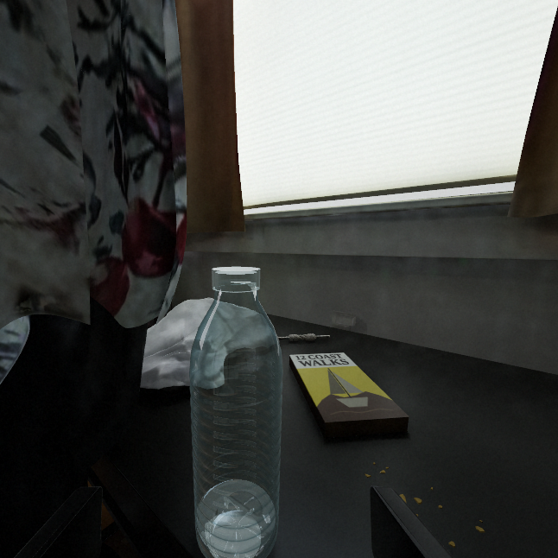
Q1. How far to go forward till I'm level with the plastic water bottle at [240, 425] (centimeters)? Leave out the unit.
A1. 5

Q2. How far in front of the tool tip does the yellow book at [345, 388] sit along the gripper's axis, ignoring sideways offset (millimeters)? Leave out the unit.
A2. 271

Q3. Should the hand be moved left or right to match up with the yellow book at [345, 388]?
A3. right

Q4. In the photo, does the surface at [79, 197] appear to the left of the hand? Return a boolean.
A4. True

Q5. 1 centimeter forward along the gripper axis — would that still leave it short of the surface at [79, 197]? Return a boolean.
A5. True

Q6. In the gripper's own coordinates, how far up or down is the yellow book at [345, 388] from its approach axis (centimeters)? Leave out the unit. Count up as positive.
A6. -4

